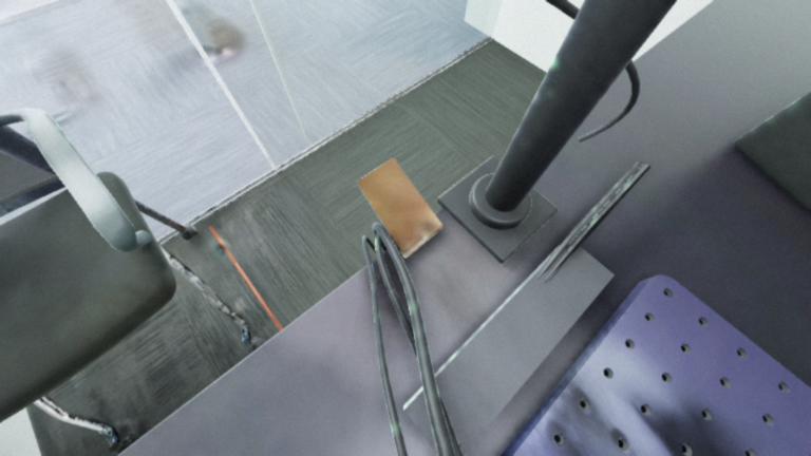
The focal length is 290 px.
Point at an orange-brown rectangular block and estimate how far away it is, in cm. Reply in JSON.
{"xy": [408, 226], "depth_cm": 22.1}
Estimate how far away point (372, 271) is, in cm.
19.8
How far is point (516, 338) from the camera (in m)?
0.179
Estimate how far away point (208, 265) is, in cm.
103.8
